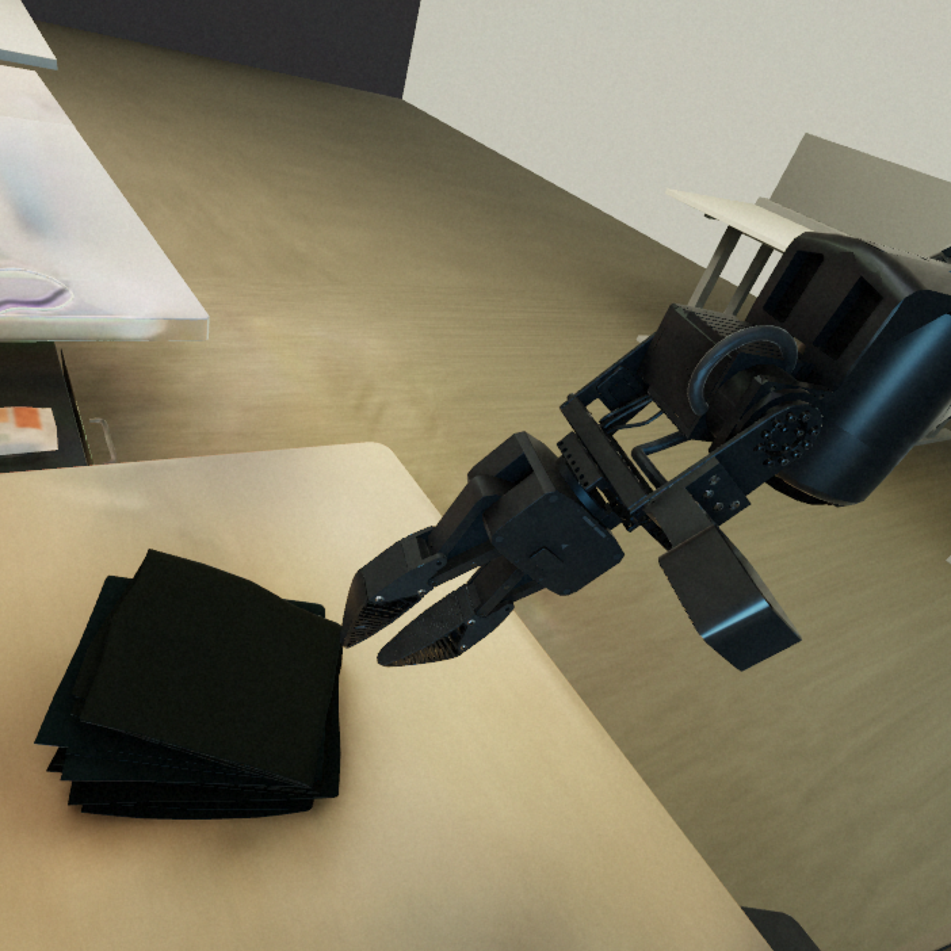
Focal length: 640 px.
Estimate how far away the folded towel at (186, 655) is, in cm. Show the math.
Physical size ≈ 17.2 cm
Opposite edges: (99, 629), (330, 699)
Apparent size = √((330 - 99)² + (699 - 629)²) = 241 px
Depth = focal length × physical size / apparent size = 640 × 17.2 / 241 = 45.7 cm
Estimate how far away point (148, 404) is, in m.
2.04
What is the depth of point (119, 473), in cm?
67.3
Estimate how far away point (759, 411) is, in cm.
28.1
